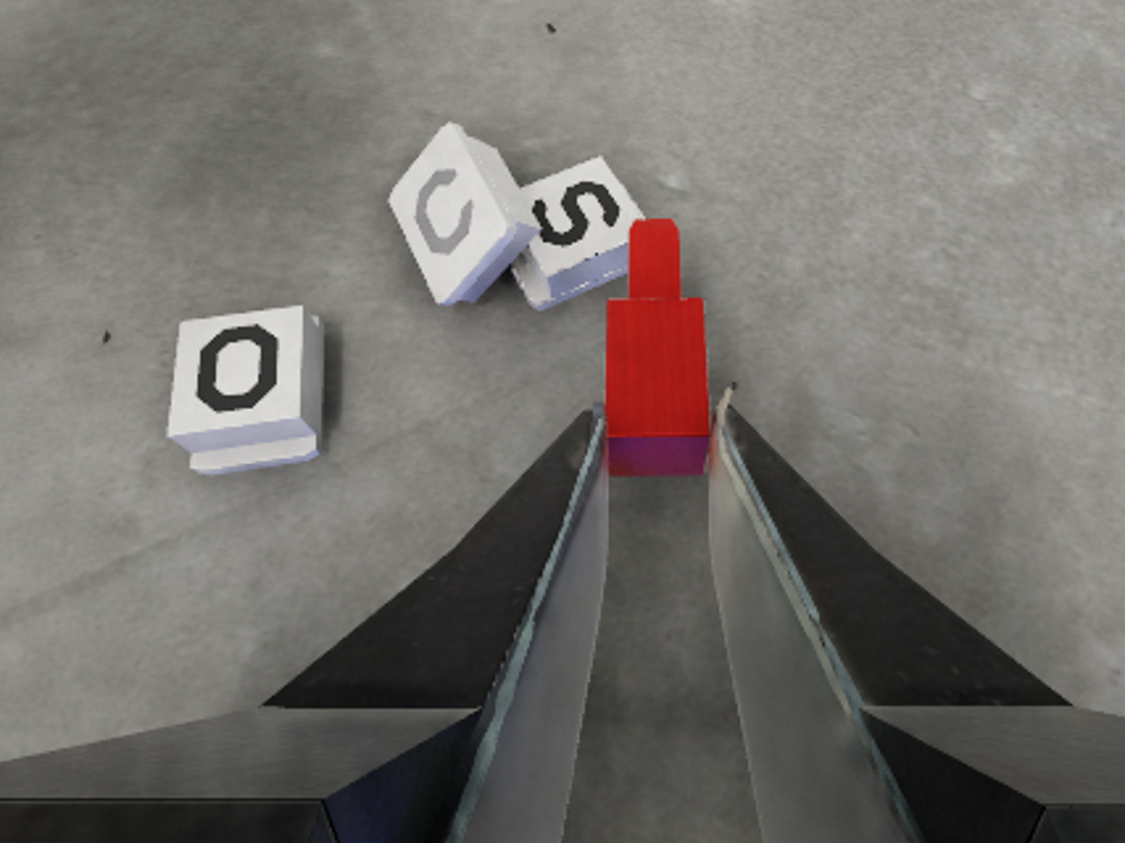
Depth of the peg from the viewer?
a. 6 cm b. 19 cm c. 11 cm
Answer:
c
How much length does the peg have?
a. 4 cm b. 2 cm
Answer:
a
